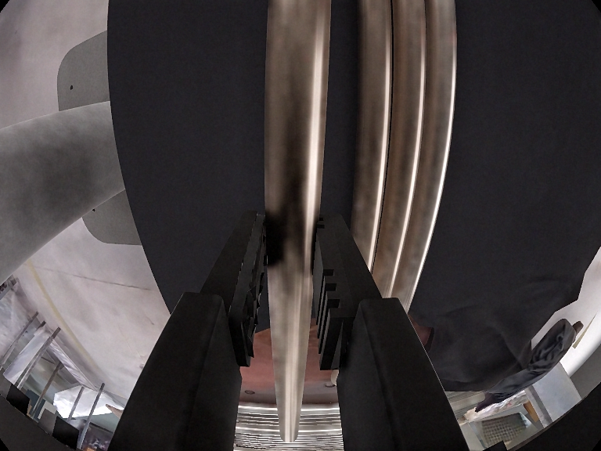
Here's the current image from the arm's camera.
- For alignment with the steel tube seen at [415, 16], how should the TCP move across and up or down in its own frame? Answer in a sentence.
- The sideways and vertical offset from the gripper's axis to the steel tube seen at [415, 16] is 4.8 cm right and 7.8 cm up.
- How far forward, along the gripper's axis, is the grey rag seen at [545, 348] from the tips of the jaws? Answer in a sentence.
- The grey rag seen at [545, 348] lies ahead of the gripper tips, along the gripper axis, by 3.7 cm.
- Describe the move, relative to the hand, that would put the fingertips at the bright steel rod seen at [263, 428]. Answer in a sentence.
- The three-part move needed to put the fingertips on the bright steel rod seen at [263, 428] is 4.2 cm left, 28.8 cm down and 3.3 cm forward.
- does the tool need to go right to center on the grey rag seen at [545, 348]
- Yes
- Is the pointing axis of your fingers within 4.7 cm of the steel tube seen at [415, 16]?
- No
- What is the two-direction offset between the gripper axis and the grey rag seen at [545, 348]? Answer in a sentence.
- To center the grey rag seen at [545, 348] on the tool axis, the gripper moves 36.0 cm right and 22.2 cm down.
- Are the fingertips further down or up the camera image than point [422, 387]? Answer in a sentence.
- The fingertips are further up in the camera image.
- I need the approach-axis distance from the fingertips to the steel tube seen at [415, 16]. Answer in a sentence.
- Depth-wise, along the approach, the steel tube seen at [415, 16] lies in front of the fingers by 3.7 cm.
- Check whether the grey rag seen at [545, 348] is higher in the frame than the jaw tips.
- No.
